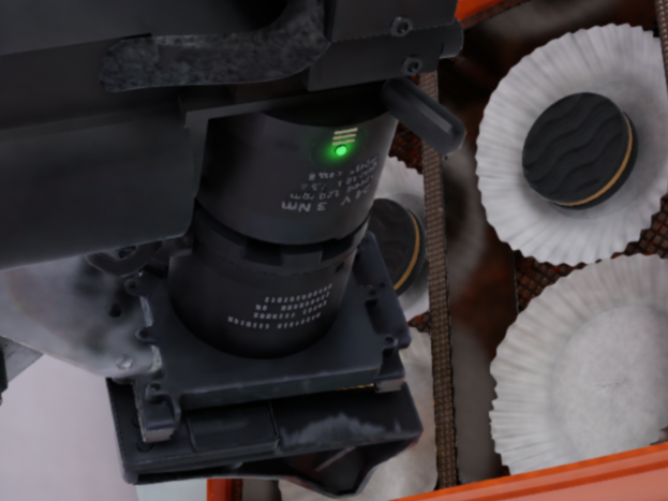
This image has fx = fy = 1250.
### Report the depth value at the round black cookie @ <596, 149>.
(1) 26.8 cm
(2) 48.2 cm
(3) 14.9 cm
(2)

### Looking at this photo, what's the depth of the surface at <321, 427>?
(1) 24.1 cm
(2) 40.9 cm
(3) 8.4 cm
(4) 14.2 cm
(2)

### How far away from the viewer does the surface at <594, 326> sit?
(1) 47.3 cm
(2) 259.7 cm
(3) 83.4 cm
(4) 147.2 cm
(1)

### For my depth test, please say which of the surface at <473, 29> and the surface at <347, 360> is the farther object.
(1) the surface at <347, 360>
(2) the surface at <473, 29>
(2)

### How far does the surface at <273, 362> lie from the point of view of this shot?
(1) 18.8 cm
(2) 39.2 cm
(3) 81.7 cm
(2)

### Please compare the surface at <602, 250> and the surface at <69, 104> and say which is nearer to the camera.
(1) the surface at <69, 104>
(2) the surface at <602, 250>
(1)

